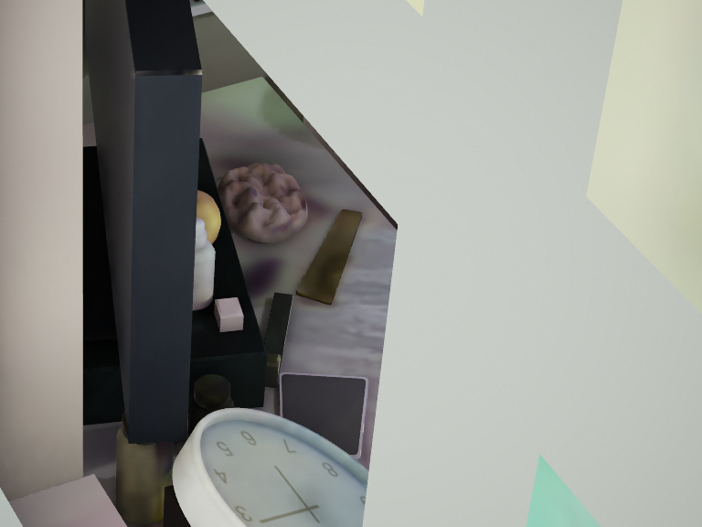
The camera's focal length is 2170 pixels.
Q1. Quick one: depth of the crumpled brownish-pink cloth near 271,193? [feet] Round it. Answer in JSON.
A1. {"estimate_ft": 10}

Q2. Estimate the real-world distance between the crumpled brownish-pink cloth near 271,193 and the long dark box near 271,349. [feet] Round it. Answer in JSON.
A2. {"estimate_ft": 1}

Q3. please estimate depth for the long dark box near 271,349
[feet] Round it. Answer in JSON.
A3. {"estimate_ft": 9}

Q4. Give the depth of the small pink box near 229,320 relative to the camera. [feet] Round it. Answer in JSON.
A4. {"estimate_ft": 9}

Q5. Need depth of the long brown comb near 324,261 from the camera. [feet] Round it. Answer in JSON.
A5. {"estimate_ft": 9}

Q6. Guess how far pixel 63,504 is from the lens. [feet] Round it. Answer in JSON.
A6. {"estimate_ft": 8}

